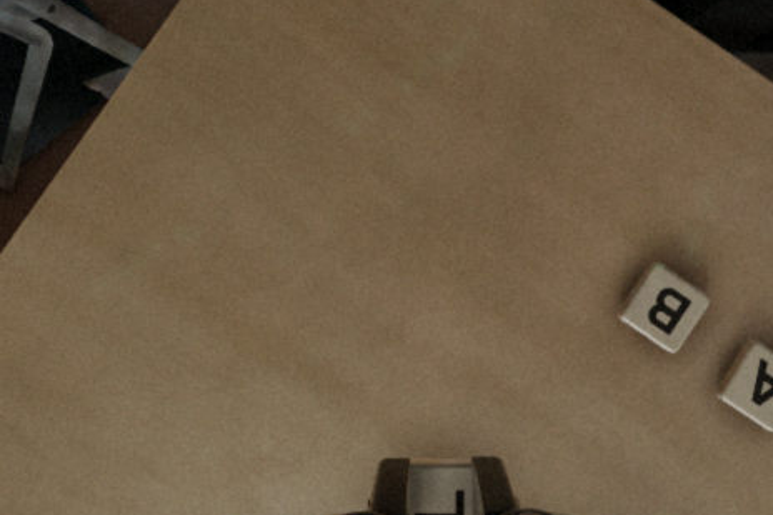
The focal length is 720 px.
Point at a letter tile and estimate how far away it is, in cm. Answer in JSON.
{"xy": [650, 309], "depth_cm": 19.9}
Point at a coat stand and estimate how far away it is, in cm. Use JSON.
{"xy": [29, 2], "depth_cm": 53.4}
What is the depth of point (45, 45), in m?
0.659
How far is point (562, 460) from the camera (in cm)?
20.2
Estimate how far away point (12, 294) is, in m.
0.201
